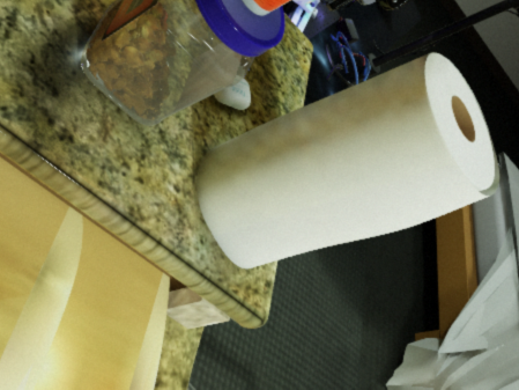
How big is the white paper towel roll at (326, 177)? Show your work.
True span ≈ 30.4 cm
Edge pixels: (207, 225), (482, 115)
Apparent span = √((482 − 207)² + (225 − 115)²) = 296 px
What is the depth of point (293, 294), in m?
2.347
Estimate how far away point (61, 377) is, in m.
0.592
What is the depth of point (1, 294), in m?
0.577
